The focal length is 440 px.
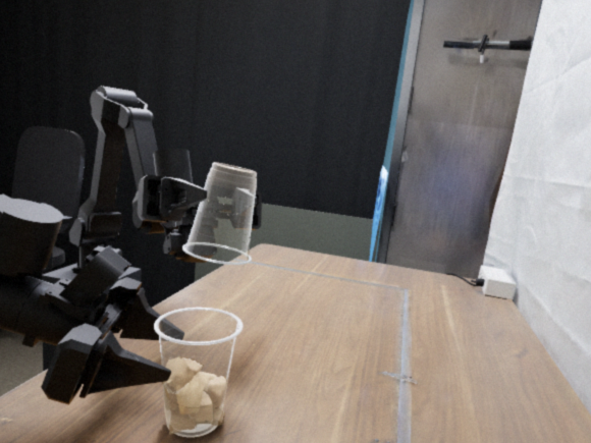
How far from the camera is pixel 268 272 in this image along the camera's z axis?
1113 millimetres

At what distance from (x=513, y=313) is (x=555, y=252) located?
0.21 m

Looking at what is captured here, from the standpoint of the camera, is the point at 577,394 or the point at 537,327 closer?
the point at 577,394

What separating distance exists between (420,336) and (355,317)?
5.28 inches

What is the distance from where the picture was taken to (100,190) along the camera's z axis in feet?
3.00

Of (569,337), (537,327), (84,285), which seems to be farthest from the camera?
(537,327)

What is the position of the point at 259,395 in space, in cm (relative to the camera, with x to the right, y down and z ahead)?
(-4.7, 23.2, 57.9)

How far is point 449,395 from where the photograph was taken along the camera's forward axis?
61.8 cm

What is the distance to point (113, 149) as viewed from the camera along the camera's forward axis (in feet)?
2.93

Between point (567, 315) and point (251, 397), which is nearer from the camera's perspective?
point (251, 397)

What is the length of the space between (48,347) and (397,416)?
78.7cm

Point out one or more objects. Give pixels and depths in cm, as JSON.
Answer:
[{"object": "empty clear plastic cup", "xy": [213, 233], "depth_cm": 57.5}, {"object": "white power socket box", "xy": [493, 287], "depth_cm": 108.5}]

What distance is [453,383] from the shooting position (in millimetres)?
653

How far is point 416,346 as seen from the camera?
767mm

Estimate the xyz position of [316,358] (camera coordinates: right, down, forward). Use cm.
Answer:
(3.4, 21.9, 69.1)

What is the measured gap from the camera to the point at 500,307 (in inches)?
40.27

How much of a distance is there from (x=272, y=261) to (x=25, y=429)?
777 mm

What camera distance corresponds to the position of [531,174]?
1.09m
